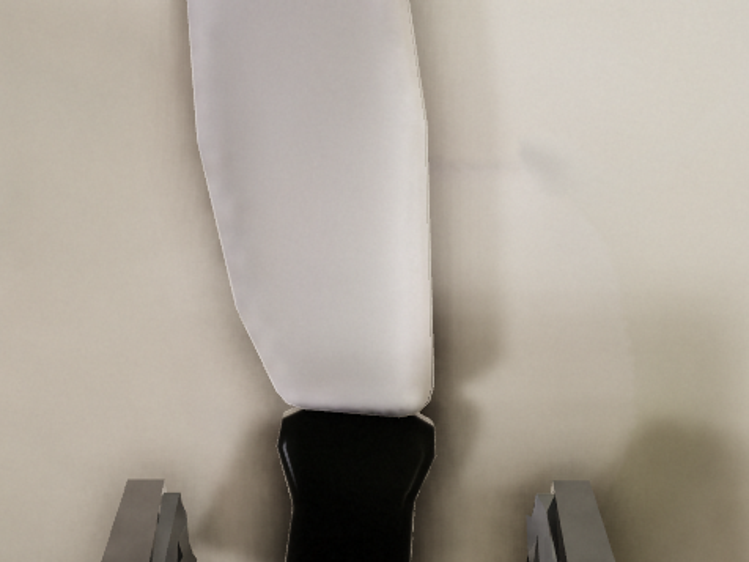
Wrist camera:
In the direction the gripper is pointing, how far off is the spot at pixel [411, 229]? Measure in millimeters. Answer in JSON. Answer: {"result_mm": 19}
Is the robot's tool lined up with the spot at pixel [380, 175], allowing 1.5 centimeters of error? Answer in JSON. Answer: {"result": false}
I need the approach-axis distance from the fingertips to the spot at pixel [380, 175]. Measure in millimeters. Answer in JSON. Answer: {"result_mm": 22}
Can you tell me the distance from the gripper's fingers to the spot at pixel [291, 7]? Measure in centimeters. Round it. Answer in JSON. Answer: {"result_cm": 6}
